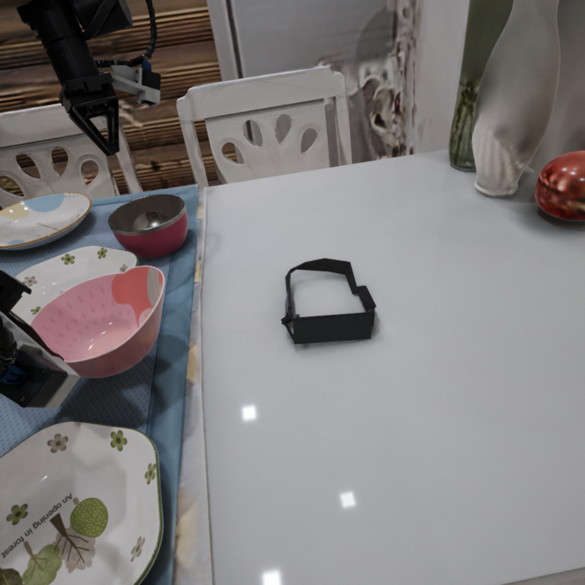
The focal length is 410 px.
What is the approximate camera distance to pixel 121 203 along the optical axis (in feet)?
2.746

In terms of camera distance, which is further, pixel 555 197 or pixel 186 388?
pixel 555 197

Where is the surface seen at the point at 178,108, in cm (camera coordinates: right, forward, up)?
(-24.0, 87.3, 38.8)

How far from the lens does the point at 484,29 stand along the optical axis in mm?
666

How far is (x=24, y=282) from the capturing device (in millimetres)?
602

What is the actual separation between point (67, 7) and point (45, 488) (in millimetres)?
603

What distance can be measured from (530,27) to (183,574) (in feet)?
2.449

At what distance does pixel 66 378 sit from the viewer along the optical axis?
12.07 inches

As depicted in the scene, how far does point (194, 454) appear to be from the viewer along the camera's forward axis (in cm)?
39.2

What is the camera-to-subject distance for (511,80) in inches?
23.40

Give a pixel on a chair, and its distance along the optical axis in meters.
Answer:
(289, 95), 0.900 meters

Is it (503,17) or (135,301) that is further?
(503,17)

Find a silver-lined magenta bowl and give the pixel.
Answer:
(147, 217)

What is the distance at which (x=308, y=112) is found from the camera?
36.67 inches

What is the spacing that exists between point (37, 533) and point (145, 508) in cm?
9.7

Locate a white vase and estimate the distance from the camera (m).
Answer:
(515,124), 0.622 m

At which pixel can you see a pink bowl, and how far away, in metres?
(110,331), 0.484 metres

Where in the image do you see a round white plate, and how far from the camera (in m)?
(39, 216), 0.813 m

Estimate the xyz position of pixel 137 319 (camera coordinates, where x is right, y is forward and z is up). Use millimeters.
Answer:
(-182, 487, -32)

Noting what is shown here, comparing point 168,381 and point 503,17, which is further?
point 503,17

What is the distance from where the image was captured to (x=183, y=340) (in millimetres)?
506

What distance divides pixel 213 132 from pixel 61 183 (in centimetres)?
36.8
